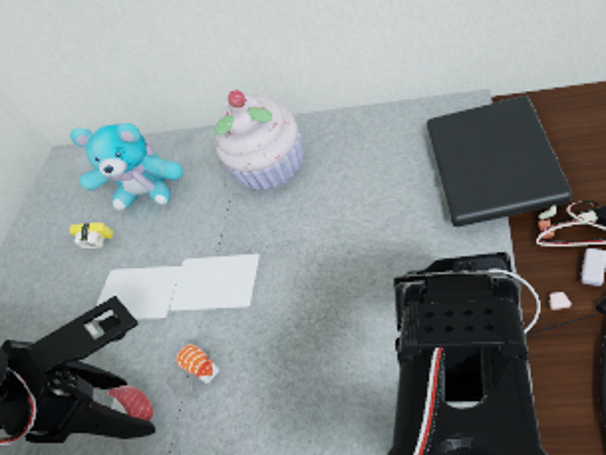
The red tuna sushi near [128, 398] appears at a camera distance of 0.411 m.
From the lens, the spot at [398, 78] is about 0.614 m away.
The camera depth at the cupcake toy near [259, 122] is 0.548 m.
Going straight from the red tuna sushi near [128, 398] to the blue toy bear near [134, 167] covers 0.284 m.
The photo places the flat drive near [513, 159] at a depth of 0.484 m.
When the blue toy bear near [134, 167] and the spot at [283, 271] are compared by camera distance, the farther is the blue toy bear near [134, 167].
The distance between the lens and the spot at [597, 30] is 0.528 m.
